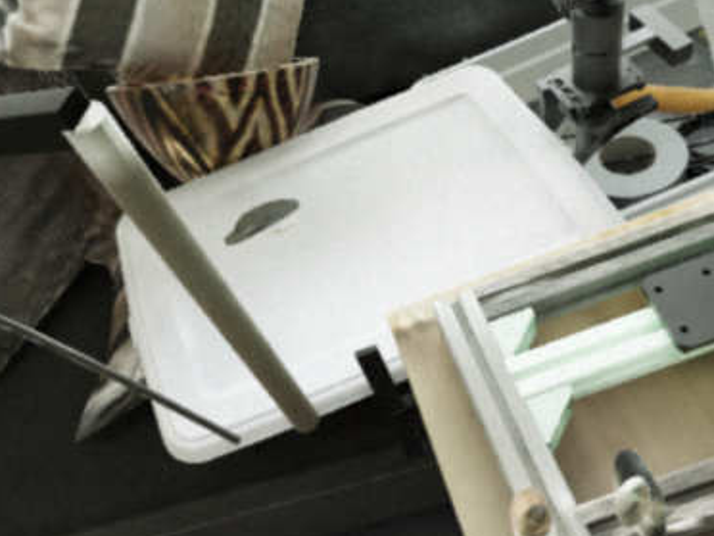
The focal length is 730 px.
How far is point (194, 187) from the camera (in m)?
1.006
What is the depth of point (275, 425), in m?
0.774
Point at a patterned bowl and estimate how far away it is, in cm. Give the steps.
Pixel: (171, 123)
Edge pixels: (136, 136), (306, 111)
Apparent span = sqrt((306 - 136)^2 + (136 - 111)^2) = 172 px
True span: about 24.3 cm
Distance = focal length * true span / apparent span = 730 * 24.3 / 172 = 103.1 cm
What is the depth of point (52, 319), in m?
1.175
